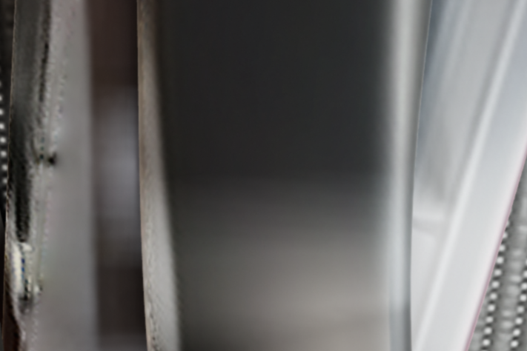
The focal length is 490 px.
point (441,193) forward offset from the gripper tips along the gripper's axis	1.2 in
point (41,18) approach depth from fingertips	1.2 in
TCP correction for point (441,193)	1.5 in right, 0.7 in up
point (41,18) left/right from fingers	1.9 in left
